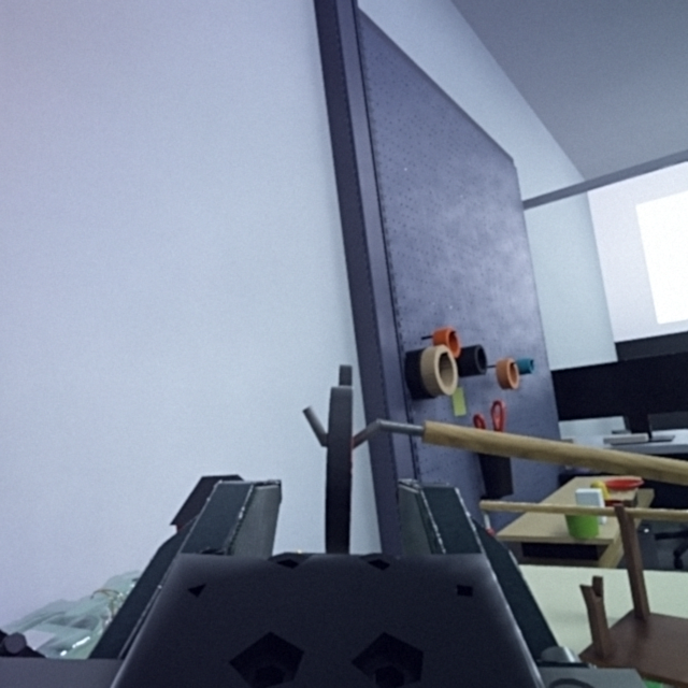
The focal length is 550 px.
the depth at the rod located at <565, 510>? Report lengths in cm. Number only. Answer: 53.9
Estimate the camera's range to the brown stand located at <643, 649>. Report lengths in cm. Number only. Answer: 43.2
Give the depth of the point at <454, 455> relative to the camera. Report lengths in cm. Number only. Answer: 153.7
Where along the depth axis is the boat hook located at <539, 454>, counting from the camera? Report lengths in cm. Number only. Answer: 19.4
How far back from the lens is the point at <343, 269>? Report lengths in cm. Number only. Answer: 134.9
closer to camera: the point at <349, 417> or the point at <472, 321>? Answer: point at <349, 417>
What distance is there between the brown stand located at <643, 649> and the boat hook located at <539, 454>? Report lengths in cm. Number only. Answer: 35.2
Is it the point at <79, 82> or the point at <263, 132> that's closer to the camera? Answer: point at <79, 82>
